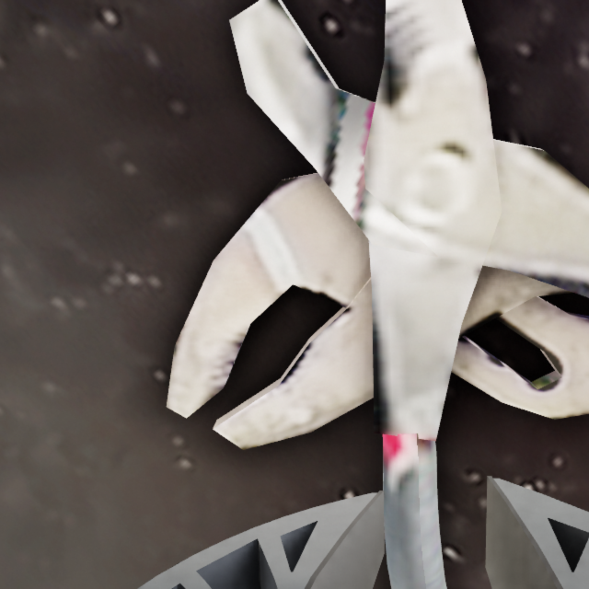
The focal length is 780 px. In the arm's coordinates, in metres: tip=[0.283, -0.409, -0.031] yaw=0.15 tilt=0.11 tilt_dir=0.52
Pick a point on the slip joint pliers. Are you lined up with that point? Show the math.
Slip joint pliers: pixel (430, 180)
Going straight down, the gripper lands at: (416, 459)
Gap right in the picture: about 0.003 m
Gap up in the picture: about 0.052 m
Picture right, in the arm's axes = (cos(yaw), sin(yaw)) = (cos(0.15), sin(0.15)) = (0.989, 0.149)
Picture up, in the arm's axes = (-sin(yaw), cos(yaw)) = (-0.149, 0.989)
Move = gap right * picture right + gap up * picture up = 0.003 * (0.989, 0.149) + 0.052 * (-0.149, 0.989) = (-0.005, 0.052) m
Goal = tip + move = (0.283, -0.409) + (-0.005, 0.052) = (0.278, -0.357) m
Distance to move = sqrt((-0.005)^2 + 0.052^2) = 0.052 m
Lined up (within 0.02 m)? 0.052 >= 0.02, so no
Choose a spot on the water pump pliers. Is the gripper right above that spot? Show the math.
Water pump pliers: pixel (307, 218)
Going straight down, the gripper lands at: (416, 459)
Gap right in the picture: about -0.019 m
Gap up in the picture: about 0.045 m
Picture right, in the arm's axes = (cos(yaw), sin(yaw)) = (cos(0.15), sin(0.15)) = (0.989, 0.149)
Picture up, in the arm's axes = (-sin(yaw), cos(yaw)) = (-0.149, 0.989)
Move = gap right * picture right + gap up * picture up = -0.019 * (0.989, 0.149) + 0.045 * (-0.149, 0.989) = (-0.025, 0.042) m
Goal = tip + move = (0.283, -0.409) + (-0.025, 0.042) = (0.258, -0.367) m
Distance to move = sqrt((-0.025)^2 + 0.042^2) = 0.049 m
Lined up (within 0.02 m)? 0.049 >= 0.02, so no
